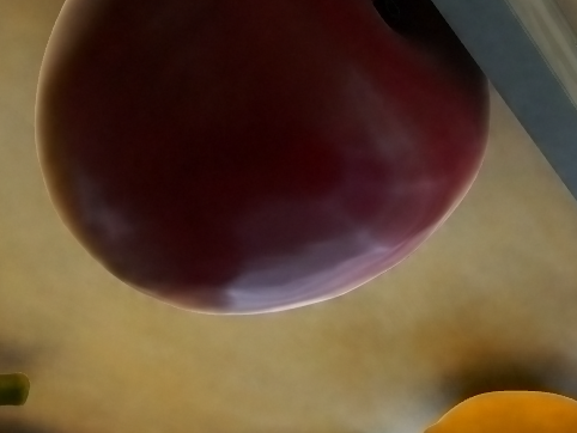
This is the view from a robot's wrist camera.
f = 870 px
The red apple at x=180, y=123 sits 120 mm from the camera.
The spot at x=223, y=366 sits 285 mm from the camera.
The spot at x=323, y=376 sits 287 mm from the camera.
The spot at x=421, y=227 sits 136 mm from the camera.
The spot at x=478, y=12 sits 124 mm from the camera.
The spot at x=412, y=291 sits 254 mm from the camera.
